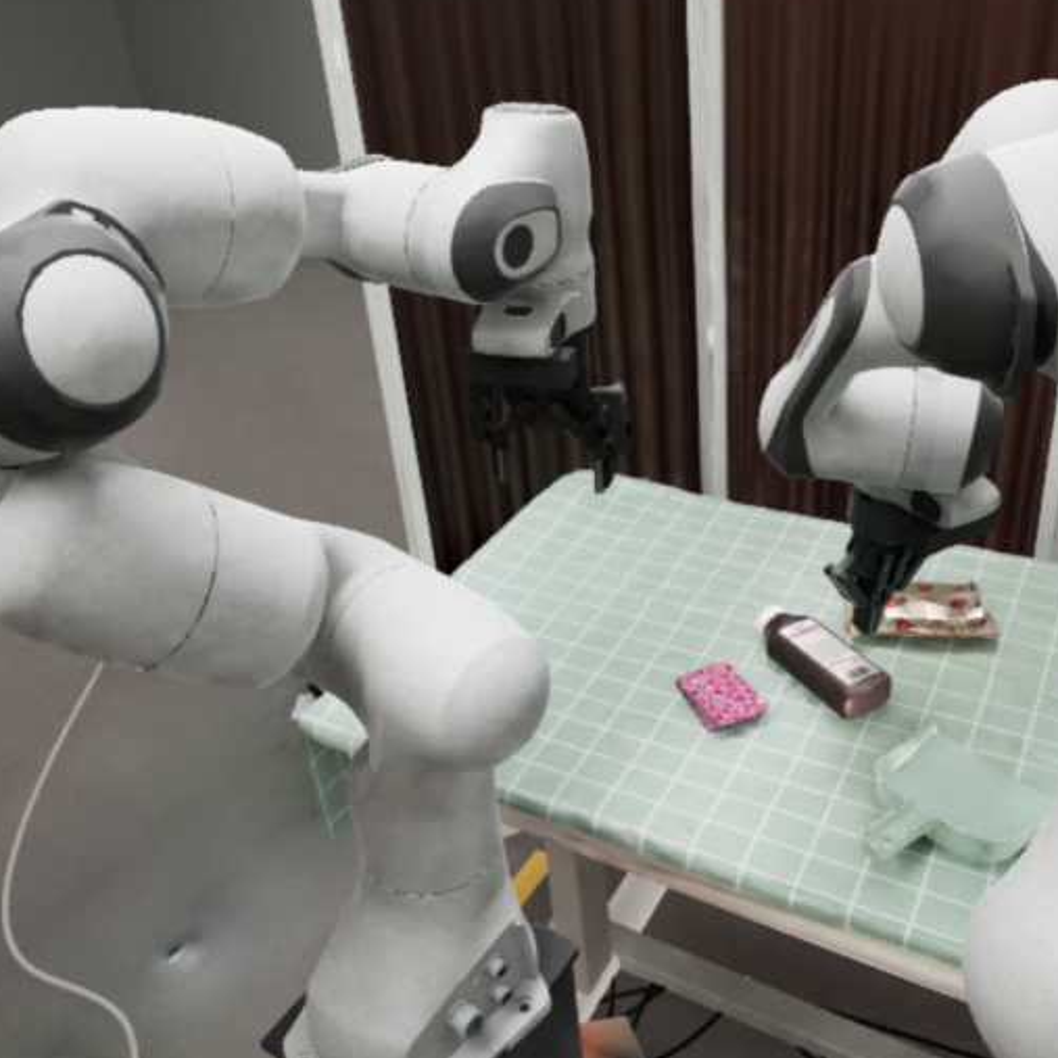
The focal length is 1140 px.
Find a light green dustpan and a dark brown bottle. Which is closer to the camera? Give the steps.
Light green dustpan: at (958, 819), depth ≈ 101.7 cm
Dark brown bottle: at (806, 643), depth ≈ 119.7 cm
Compare the depths: 101.7 < 119.7
Closer: light green dustpan
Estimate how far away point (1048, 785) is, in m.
1.044
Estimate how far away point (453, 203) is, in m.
0.811
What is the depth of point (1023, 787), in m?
1.041
